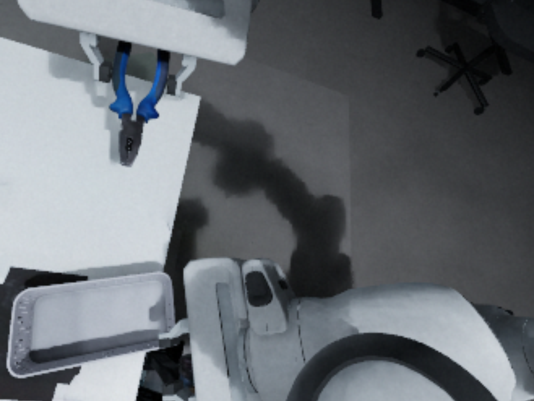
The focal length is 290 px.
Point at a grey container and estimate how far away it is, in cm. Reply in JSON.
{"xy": [124, 319], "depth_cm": 39.0}
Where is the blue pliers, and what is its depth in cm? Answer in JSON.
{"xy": [130, 129], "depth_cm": 28.7}
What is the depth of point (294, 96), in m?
1.696
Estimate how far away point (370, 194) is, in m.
1.577
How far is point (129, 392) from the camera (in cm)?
36.4
